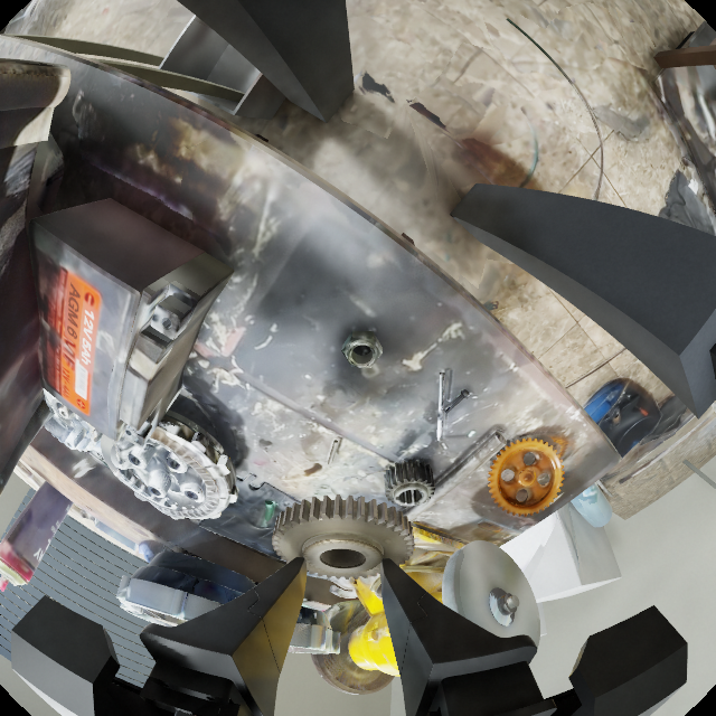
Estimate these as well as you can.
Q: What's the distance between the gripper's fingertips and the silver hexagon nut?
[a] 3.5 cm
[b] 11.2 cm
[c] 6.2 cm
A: [b]
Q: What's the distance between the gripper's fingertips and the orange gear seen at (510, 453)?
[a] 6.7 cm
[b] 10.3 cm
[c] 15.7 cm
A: [c]
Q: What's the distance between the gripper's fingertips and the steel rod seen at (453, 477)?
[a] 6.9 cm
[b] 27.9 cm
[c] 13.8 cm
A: [c]
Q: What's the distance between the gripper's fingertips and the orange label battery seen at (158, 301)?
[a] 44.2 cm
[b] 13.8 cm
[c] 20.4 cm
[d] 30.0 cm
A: [b]
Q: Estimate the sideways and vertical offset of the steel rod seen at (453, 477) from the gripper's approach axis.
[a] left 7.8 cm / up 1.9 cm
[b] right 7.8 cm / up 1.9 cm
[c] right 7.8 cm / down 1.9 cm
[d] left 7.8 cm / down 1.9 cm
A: [c]
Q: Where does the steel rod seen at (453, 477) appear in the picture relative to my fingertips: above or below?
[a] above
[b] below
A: [a]
